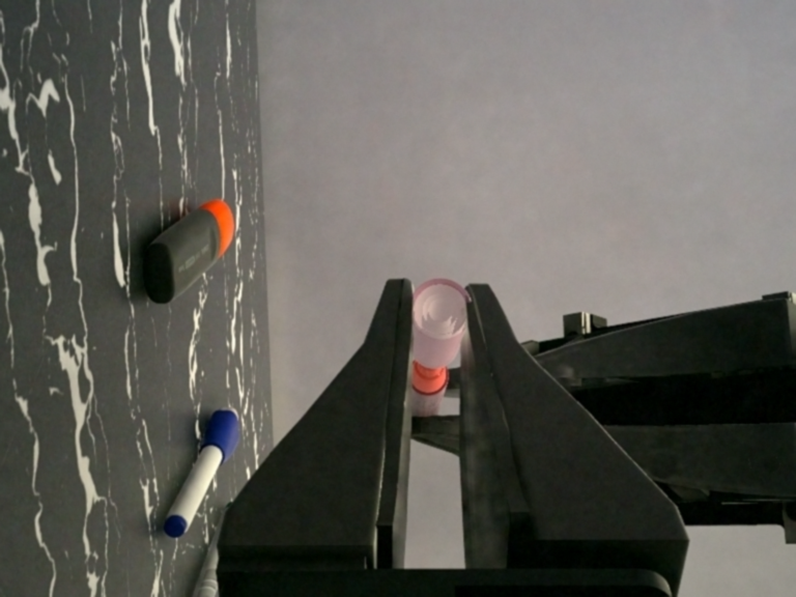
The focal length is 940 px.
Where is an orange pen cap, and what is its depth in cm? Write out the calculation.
Position in the image: (225, 234)
Edges: (210, 201), (229, 243)
Size in the image = sqrt((229 - 210)^2 + (243 - 201)^2) = 46 px
Actual size: about 2.3 cm
Depth = focal length * actual size / size in the image = 940 * 2.3 / 46 = 47.0 cm
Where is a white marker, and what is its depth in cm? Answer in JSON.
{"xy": [176, 514], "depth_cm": 39.4}
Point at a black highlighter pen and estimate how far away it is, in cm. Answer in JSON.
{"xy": [197, 235], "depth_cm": 39.5}
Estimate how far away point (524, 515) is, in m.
0.135
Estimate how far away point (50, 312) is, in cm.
26.7
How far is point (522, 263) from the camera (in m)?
0.724
